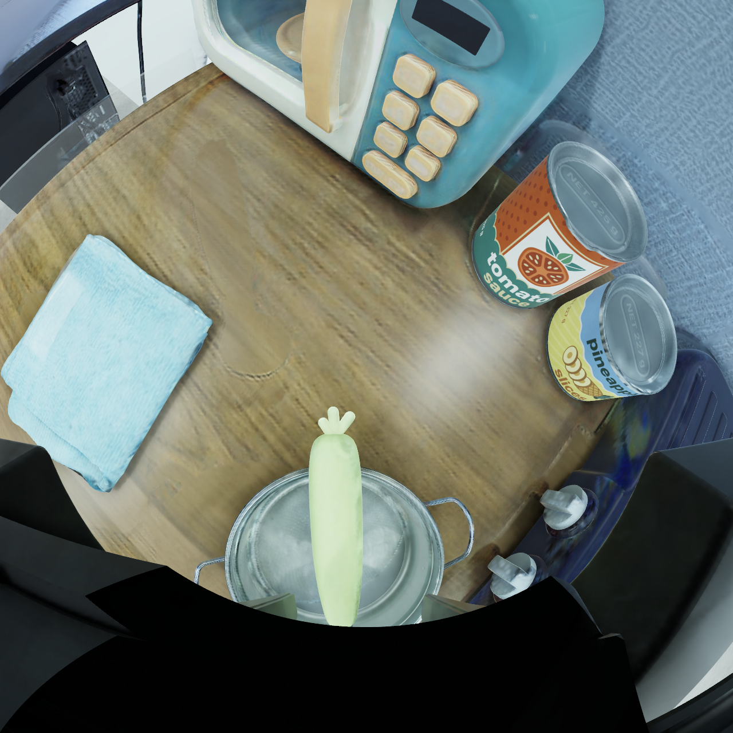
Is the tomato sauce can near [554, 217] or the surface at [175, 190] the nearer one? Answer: tomato sauce can near [554, 217]
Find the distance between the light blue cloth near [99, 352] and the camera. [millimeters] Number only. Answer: 169
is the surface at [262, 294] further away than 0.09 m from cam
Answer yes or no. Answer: yes
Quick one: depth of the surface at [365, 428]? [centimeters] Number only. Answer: 19.4
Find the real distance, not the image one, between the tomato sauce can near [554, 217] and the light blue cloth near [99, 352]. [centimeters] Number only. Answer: 23.5
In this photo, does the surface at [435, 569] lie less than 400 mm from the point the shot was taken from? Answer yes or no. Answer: yes
